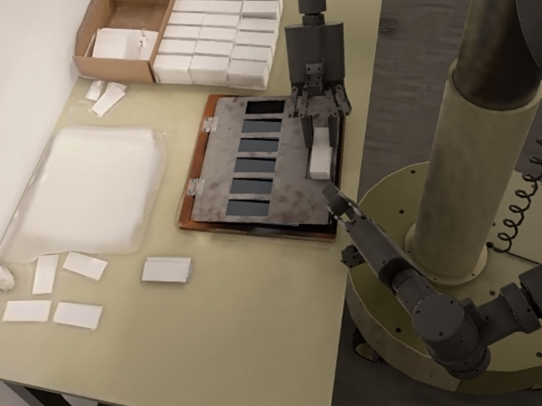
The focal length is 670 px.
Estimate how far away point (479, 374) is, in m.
0.778
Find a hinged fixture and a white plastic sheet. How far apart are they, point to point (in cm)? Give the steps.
Hinged fixture: at (293, 160), depth: about 119.6 cm
White plastic sheet: at (119, 187), depth: about 123.8 cm
Difference in the image plane: about 32.2 cm
Depth difference = 123.8 - 119.6 = 4.2 cm
Distance = sqrt(difference in the image plane^2 + depth difference^2) = sqrt(32.2^2 + 4.2^2) = 32.5 cm
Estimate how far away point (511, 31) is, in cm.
97.5
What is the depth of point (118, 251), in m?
1.164
